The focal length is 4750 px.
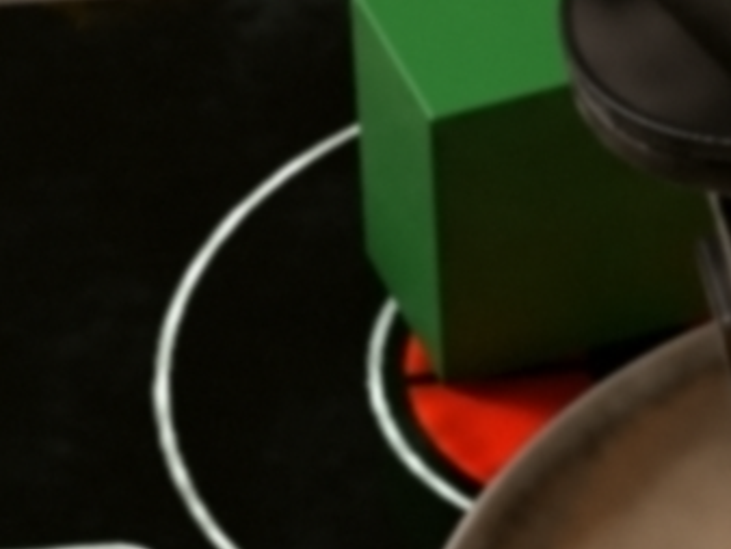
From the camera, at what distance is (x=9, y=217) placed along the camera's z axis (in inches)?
21.56

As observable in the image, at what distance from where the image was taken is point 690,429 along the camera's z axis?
44.6cm

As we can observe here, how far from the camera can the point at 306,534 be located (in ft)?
1.654

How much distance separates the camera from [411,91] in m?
0.501

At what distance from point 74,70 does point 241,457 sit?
0.240 feet

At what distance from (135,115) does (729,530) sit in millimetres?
129

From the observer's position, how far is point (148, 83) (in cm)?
56.6

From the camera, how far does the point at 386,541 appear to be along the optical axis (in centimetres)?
50.3

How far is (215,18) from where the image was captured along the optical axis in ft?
1.886

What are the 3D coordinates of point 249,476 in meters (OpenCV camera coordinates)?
(-0.012, 0.022, 0.512)

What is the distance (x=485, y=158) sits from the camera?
50.2 centimetres

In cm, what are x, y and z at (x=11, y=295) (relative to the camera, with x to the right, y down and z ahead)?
(-4.0, 0.2, 53.7)

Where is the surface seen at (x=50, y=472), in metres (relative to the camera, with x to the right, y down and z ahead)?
(-0.034, 0.021, 0.514)

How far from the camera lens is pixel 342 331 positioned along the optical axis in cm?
52.9
